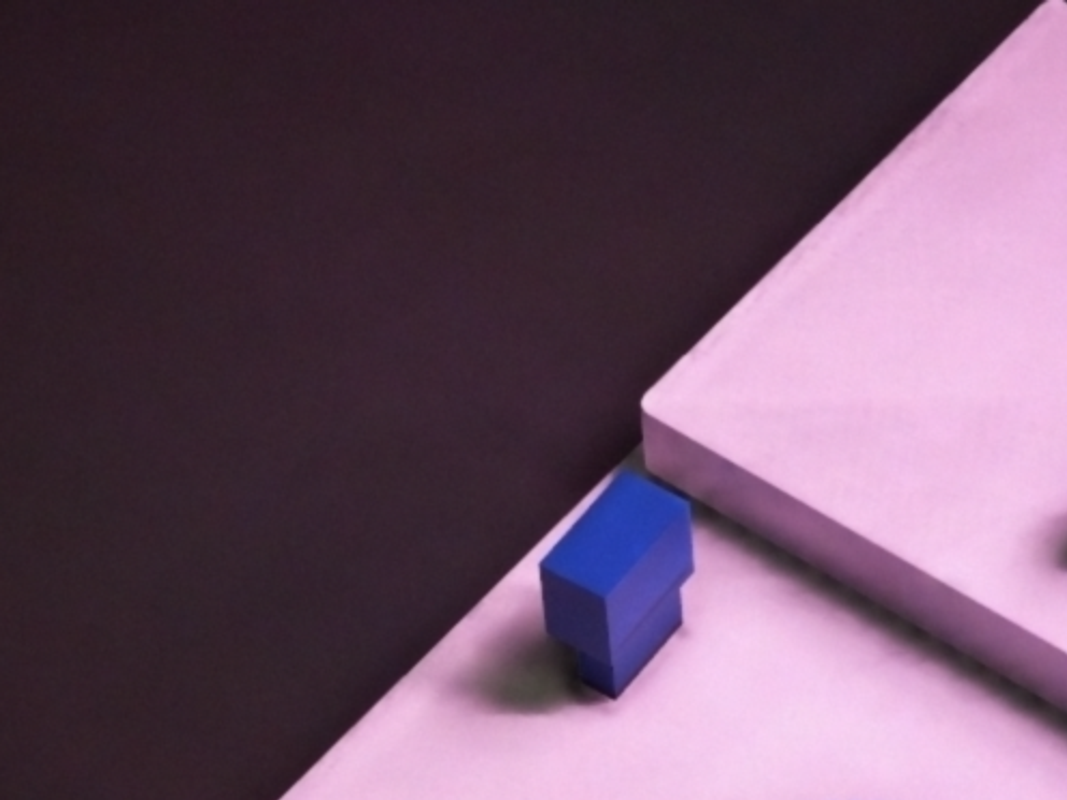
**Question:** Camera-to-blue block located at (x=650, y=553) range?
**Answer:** about 772 millimeters

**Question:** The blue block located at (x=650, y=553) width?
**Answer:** about 27 millimeters

